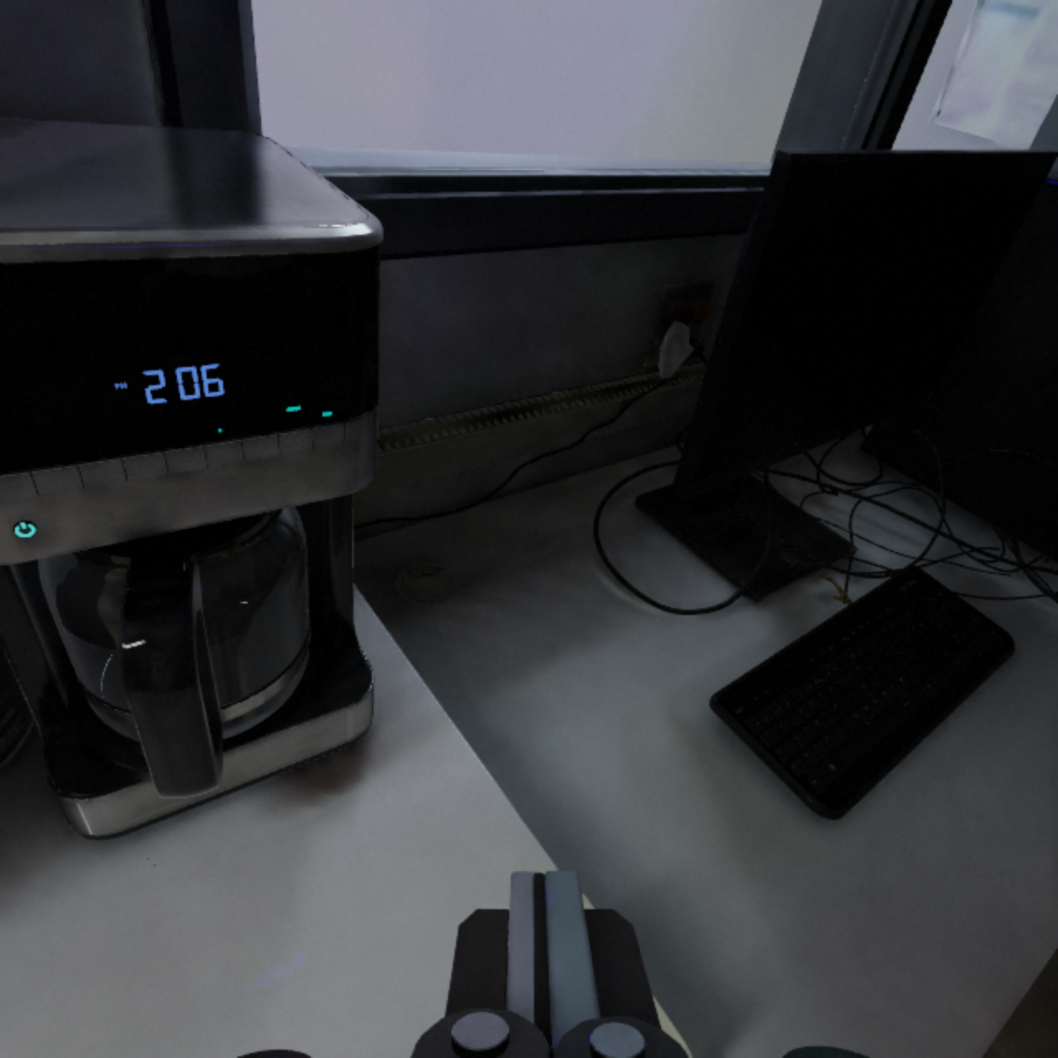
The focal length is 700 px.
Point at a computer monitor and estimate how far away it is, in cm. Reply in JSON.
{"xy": [819, 268], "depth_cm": 66.1}
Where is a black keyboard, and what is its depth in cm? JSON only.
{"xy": [835, 678], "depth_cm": 79.0}
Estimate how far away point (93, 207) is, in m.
0.267
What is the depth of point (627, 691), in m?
0.762
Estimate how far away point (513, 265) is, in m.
0.819
